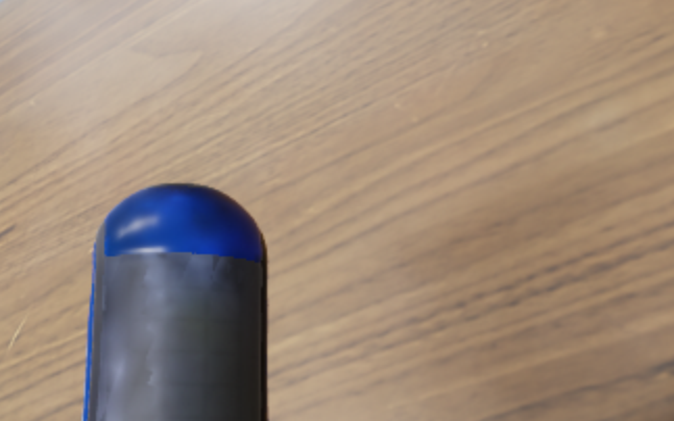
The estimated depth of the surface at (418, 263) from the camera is 0.27 meters.
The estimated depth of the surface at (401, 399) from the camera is 0.26 meters.
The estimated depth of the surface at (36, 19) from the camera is 0.39 meters.
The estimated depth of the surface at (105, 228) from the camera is 0.15 meters.
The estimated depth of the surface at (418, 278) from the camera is 0.27 meters.
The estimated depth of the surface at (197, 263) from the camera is 0.14 meters.
